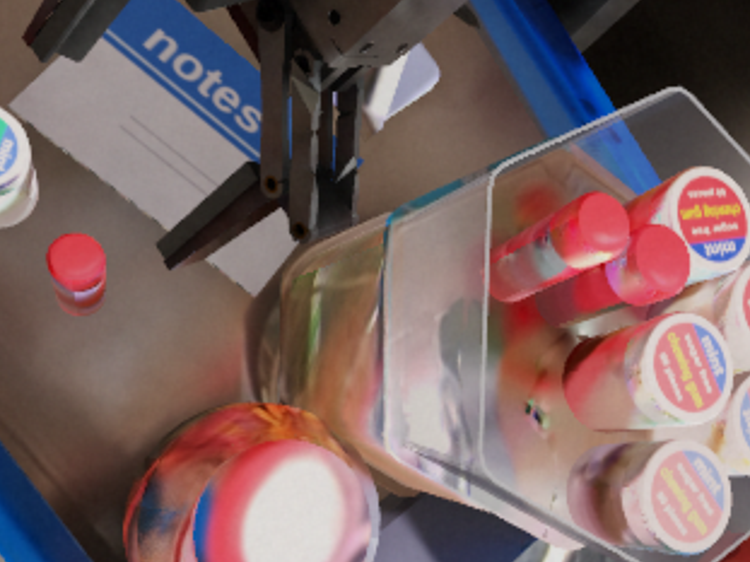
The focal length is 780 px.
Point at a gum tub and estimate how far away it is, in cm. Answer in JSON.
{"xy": [630, 486], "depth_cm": 34.2}
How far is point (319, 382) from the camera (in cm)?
48.0
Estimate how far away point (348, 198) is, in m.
0.289
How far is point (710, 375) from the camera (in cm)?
35.0
